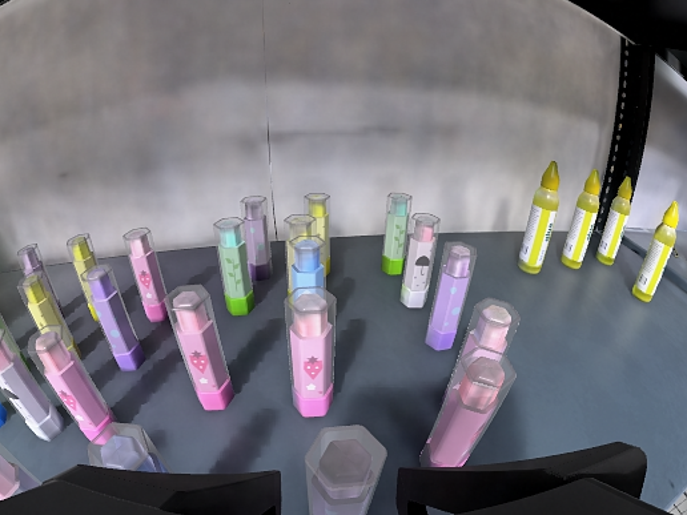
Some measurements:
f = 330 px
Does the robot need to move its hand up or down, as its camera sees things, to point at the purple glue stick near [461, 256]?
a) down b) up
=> b
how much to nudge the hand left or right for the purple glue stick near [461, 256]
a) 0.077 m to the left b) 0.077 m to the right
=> b
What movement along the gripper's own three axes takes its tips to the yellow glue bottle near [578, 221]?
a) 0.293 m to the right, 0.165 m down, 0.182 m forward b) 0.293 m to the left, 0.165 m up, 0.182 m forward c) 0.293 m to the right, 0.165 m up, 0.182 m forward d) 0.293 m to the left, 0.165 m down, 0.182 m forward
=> c
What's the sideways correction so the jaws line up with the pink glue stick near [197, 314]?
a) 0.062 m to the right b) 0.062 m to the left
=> b
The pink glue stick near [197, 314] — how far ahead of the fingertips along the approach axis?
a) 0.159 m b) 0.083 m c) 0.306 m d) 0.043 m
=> d
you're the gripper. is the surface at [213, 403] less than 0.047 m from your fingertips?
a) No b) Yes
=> a
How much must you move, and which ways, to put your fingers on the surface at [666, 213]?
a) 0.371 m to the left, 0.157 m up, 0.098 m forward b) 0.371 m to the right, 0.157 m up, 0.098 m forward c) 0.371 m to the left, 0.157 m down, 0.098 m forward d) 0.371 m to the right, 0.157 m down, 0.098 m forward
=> b
